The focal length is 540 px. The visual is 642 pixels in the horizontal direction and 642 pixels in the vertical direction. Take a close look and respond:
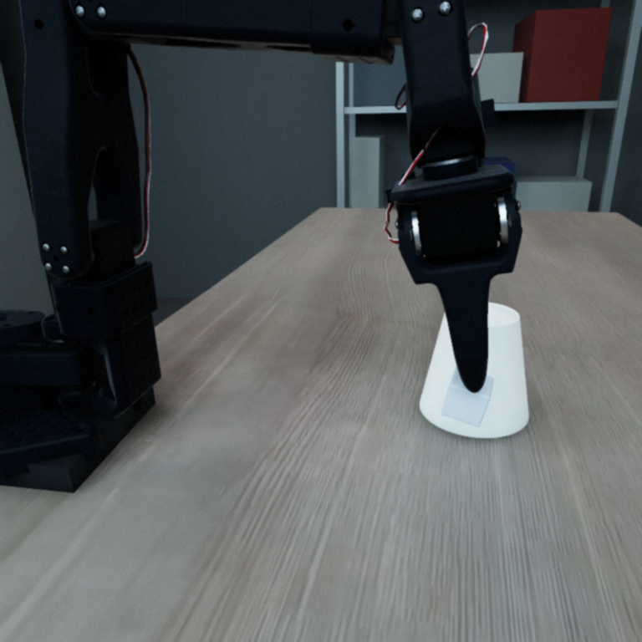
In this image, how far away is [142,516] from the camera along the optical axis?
279 mm

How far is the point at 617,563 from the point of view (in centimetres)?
24.4

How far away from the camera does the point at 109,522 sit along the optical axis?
0.900 ft

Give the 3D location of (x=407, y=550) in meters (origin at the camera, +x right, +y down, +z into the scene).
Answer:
(0.041, 0.108, 0.253)

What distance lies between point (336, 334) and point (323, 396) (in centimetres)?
11.8

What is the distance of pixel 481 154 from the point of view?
239 millimetres

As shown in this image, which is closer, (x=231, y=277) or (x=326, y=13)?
(x=326, y=13)

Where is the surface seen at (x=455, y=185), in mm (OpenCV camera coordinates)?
(53, -53, 210)

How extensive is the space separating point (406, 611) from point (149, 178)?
26.1 centimetres

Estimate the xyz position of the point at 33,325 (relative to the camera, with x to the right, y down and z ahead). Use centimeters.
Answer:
(-16.8, 0.3, 31.3)

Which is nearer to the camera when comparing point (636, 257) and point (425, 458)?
point (425, 458)

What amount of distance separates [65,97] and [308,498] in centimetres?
22.8

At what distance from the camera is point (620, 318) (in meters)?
0.524

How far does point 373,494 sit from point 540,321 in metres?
0.311

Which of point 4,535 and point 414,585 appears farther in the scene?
point 4,535

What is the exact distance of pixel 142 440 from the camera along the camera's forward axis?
0.343m

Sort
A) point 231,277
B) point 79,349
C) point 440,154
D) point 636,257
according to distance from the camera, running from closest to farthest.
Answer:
point 440,154, point 79,349, point 231,277, point 636,257

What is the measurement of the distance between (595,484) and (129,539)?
247 mm

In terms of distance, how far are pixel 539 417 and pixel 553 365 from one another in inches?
3.45

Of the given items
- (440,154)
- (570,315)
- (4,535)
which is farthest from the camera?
(570,315)

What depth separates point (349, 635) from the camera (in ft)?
0.697

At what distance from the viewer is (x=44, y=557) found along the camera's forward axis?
0.254 meters

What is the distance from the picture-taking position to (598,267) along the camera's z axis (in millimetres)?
696
